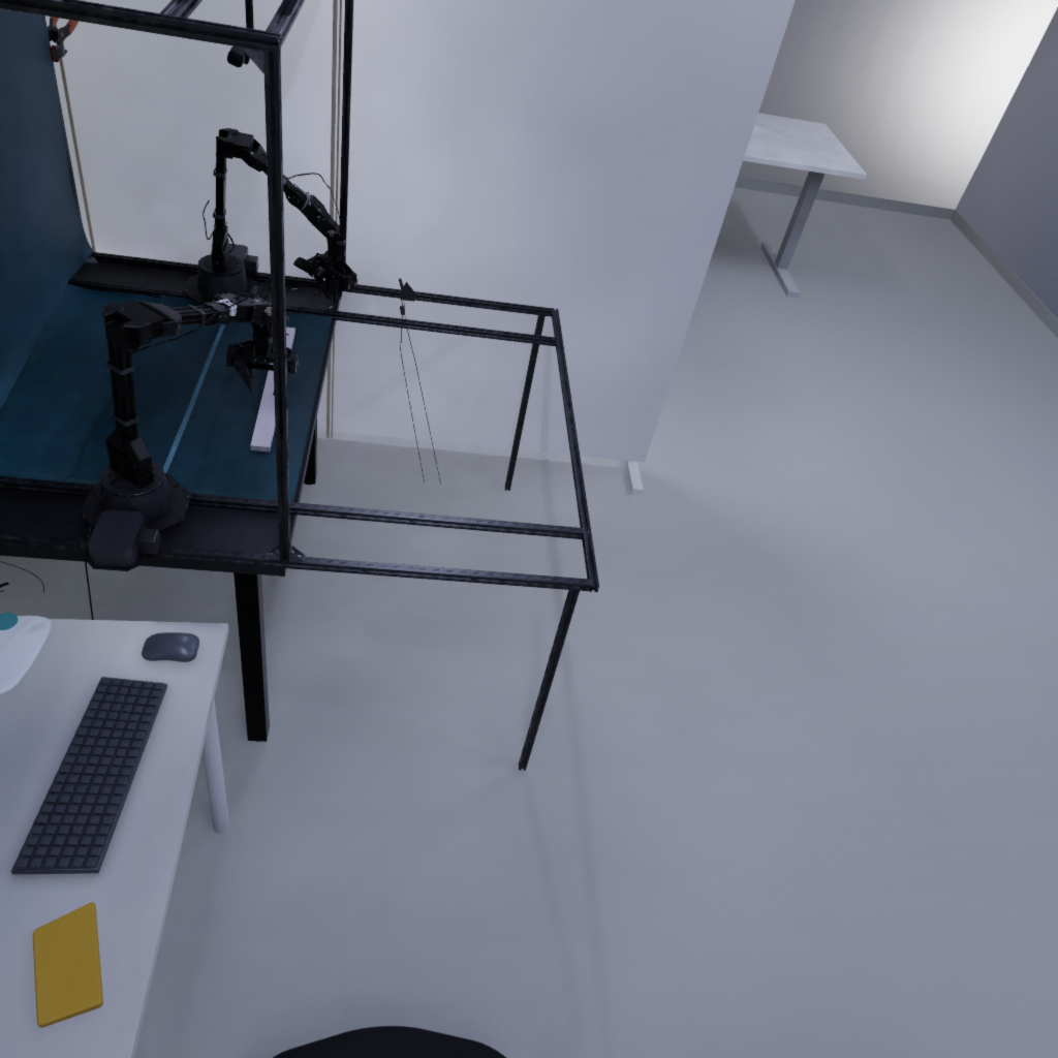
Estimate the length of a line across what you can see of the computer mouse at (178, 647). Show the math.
Physical size ≈ 10.3 cm
Opposite edges: (142, 647), (199, 647)
Size in pixels = 199 - 142 = 57 px
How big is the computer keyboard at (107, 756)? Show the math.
Physical size ≈ 35.6 cm
Opposite edges: (53, 873), (143, 680)
Size in pixels = sqrt((143 - 53)^2 + (873 - 680)^2) = 213 px
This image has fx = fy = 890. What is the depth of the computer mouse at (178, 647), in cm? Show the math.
Distance = focal length * physical size / size in pixels = 890 * 10.3 / 57 = 160.8 cm
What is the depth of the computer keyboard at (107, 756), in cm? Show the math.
Distance = focal length * physical size / size in pixels = 890 * 35.6 / 213 = 148.8 cm
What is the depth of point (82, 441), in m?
2.047
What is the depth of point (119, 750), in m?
1.508
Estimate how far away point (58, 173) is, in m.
2.363
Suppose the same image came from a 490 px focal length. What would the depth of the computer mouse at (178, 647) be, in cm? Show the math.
Distance = focal length * physical size / size in pixels = 490 * 10.3 / 57 = 88.5 cm
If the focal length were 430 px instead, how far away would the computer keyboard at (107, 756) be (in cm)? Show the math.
Distance = focal length * physical size / size in pixels = 430 * 35.6 / 213 = 71.9 cm
